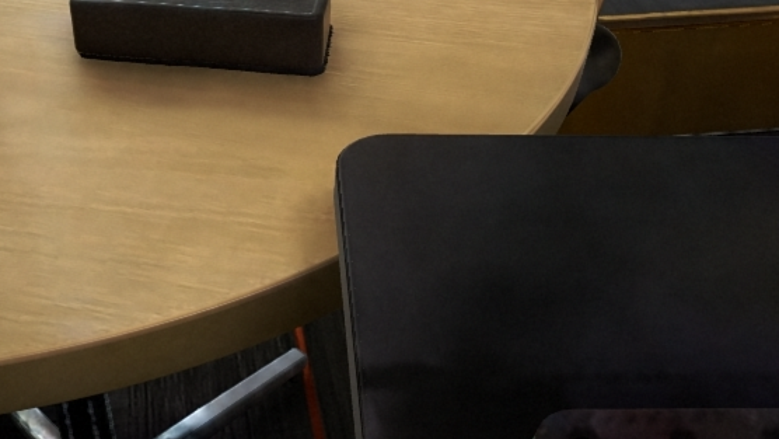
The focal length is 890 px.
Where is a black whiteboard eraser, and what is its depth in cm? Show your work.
Location: (244, 31)
Edges: (70, 9), (333, 26)
Size in pixels = √((333 - 70)² + (26 - 9)²) = 264 px
Real size ≈ 12.8 cm
Distance from the camera = focal length × real size / size in pixels = 890 × 12.8 / 264 = 43.2 cm
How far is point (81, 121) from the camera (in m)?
0.410
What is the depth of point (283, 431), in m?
1.088
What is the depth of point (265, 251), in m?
0.346
